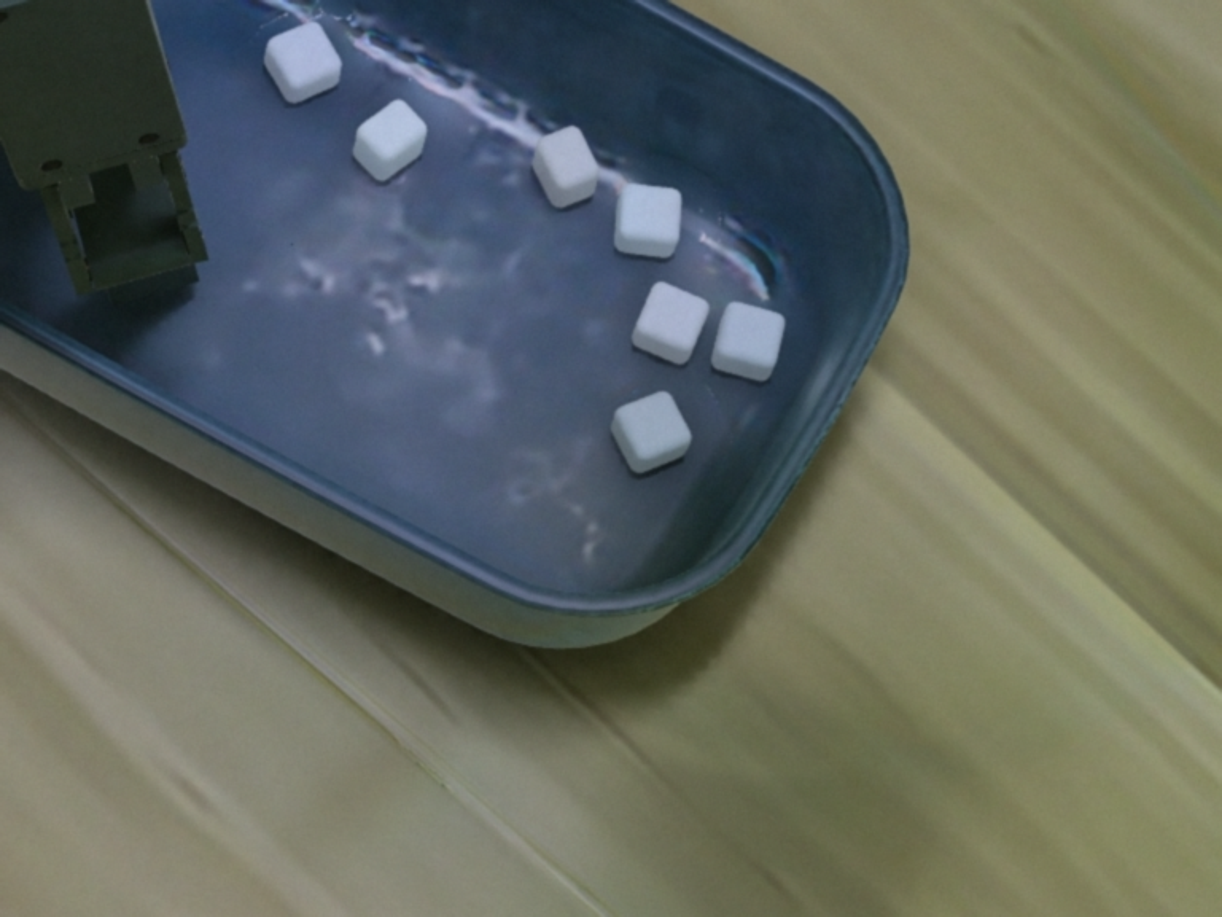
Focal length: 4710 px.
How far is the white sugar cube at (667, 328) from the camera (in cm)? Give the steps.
True size ~ 1.8 cm
Endpoints: (656, 354), (684, 291)
Size in the image = sqrt((684 - 656)**2 + (354 - 291)**2) = 69 px
Distance from the camera = focal length * true size / size in the image = 4710 * 1.8 / 69 = 122.9 cm
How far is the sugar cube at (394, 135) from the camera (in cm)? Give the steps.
True size ~ 2.0 cm
Endpoints: (360, 162), (419, 117)
Size in the image = sqrt((419 - 360)**2 + (162 - 117)**2) = 74 px
Distance from the camera = focal length * true size / size in the image = 4710 * 2.0 / 74 = 127.3 cm
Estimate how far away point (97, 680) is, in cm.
118.4
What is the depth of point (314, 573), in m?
1.20
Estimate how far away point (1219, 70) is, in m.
1.30
